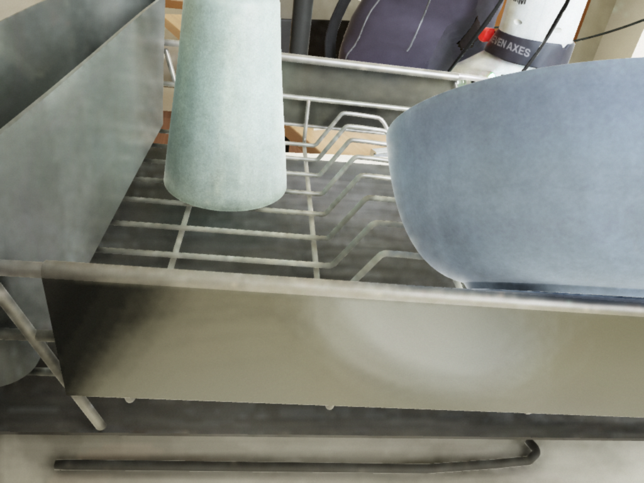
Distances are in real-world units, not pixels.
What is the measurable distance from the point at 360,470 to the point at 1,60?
28.7cm

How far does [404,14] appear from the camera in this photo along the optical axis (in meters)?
0.94

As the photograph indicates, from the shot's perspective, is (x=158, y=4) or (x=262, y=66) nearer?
(x=262, y=66)

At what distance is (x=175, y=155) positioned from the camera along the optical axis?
1.125 feet

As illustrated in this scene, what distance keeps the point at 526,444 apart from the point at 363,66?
0.32m

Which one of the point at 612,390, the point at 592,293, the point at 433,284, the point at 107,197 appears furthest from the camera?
the point at 433,284

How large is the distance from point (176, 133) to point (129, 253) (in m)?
0.09

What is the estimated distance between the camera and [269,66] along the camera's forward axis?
1.049ft

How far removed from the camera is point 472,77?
1.507 ft

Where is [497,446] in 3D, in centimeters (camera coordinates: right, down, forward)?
(9.4, 11.0, 28.0)

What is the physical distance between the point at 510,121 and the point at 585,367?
0.11 meters

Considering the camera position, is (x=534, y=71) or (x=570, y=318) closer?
(x=534, y=71)

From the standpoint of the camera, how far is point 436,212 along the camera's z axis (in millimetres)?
198

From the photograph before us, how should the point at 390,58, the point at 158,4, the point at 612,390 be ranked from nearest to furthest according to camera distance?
the point at 612,390 → the point at 158,4 → the point at 390,58

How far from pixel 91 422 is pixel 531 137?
21.1 centimetres

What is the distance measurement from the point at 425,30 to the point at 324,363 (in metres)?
0.86

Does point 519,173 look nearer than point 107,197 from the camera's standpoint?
Yes

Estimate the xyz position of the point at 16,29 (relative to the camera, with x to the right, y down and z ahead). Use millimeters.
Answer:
(-175, -121, 299)

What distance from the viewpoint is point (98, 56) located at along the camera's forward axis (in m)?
0.26

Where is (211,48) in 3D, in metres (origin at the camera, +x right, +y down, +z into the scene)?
(-0.064, -0.112, 0.303)

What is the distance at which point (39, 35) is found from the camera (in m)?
0.33

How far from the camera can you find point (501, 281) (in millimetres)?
201

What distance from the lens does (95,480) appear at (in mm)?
237
